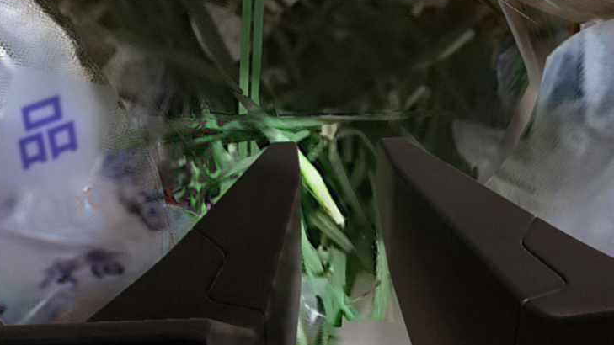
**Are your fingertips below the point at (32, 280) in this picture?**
No.

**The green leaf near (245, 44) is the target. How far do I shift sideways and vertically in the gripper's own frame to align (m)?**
Shift 0.026 m left and 0.091 m down.

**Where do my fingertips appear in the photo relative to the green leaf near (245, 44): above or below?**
In the photo, the fingertips are below the green leaf near (245, 44).

